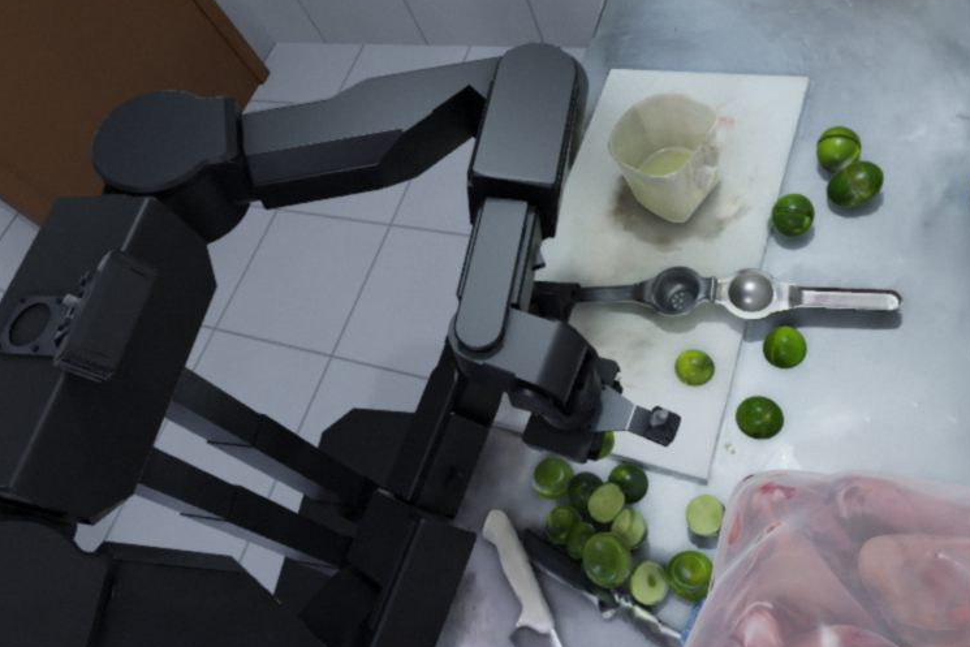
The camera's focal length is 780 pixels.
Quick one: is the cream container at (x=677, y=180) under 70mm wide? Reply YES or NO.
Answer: NO.
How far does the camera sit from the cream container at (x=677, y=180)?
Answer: 932mm.
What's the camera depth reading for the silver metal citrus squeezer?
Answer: 888mm.
